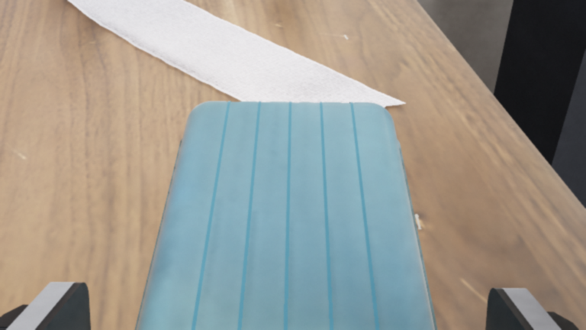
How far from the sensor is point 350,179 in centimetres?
19.1

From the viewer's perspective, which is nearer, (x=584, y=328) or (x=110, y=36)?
(x=584, y=328)

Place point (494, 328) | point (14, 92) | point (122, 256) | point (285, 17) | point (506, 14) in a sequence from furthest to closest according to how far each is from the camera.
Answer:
point (506, 14)
point (285, 17)
point (14, 92)
point (122, 256)
point (494, 328)

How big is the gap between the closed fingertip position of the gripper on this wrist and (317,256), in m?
0.019

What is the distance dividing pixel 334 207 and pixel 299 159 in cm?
2.3

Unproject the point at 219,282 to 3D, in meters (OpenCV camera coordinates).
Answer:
(-0.017, 0.027, 0.160)

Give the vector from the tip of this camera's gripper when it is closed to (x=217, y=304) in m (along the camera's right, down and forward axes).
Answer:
(-0.016, -0.002, 0.001)

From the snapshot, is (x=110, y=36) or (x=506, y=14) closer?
(x=110, y=36)

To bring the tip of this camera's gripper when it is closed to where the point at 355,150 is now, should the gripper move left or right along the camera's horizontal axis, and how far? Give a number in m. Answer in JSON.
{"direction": "right", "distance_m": 0.020}

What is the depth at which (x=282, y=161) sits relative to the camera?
0.648 ft

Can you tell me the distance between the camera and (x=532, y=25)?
0.709 meters

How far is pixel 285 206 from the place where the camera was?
0.182 meters

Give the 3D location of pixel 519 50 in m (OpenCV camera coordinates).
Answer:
(0.246, -0.124, 0.741)

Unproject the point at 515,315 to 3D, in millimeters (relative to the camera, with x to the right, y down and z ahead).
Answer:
(42, 28, 128)

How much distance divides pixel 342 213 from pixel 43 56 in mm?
230

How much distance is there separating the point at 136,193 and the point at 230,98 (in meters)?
0.076

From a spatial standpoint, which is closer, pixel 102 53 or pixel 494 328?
pixel 494 328

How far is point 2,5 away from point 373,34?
215 millimetres

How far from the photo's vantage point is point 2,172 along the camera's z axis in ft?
0.891

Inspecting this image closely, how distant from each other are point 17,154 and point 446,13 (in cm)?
105.8

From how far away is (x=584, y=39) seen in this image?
624 mm

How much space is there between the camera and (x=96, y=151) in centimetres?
28.3

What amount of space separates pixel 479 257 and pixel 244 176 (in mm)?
93

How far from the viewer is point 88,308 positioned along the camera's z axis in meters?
0.146

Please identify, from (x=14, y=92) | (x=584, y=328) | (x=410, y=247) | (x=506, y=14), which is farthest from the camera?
(x=506, y=14)

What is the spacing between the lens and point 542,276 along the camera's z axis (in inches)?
8.98
